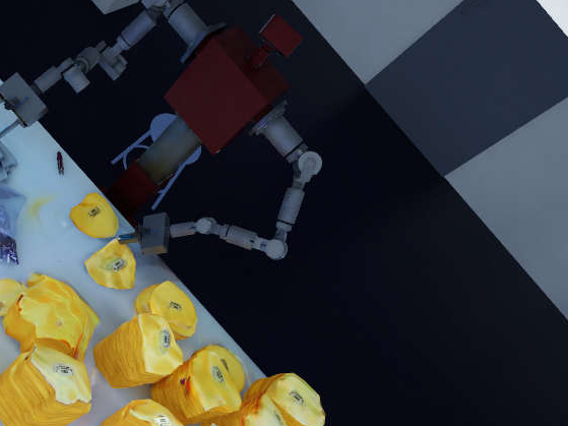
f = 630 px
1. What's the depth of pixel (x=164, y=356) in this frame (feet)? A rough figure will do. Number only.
6
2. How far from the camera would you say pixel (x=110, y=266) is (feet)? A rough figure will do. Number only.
7
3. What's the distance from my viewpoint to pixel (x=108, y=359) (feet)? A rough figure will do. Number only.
6
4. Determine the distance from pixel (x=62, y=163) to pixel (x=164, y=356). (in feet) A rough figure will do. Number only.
3
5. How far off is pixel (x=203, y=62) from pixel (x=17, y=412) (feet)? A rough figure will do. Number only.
4
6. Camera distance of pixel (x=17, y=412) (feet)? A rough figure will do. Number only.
5
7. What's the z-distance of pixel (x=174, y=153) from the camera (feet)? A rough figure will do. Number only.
7
